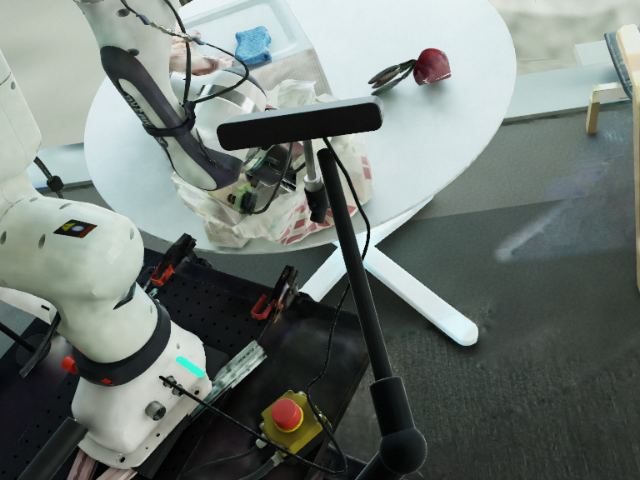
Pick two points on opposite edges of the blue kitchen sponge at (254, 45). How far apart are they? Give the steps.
Physical span ≈ 7.2 cm
Edge pixels: (235, 50), (270, 41)
Span in the image = √((270 - 235)² + (50 - 41)²) = 36 px
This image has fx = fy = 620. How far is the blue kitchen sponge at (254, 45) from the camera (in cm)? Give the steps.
Depth = focal length × physical span / span in the image = 620 × 7.2 / 36 = 124.0 cm
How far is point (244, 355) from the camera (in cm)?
97.5
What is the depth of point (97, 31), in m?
0.709
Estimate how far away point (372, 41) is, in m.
1.481
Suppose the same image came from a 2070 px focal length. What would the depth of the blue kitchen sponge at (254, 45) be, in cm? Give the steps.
Depth = focal length × physical span / span in the image = 2070 × 7.2 / 36 = 414.0 cm
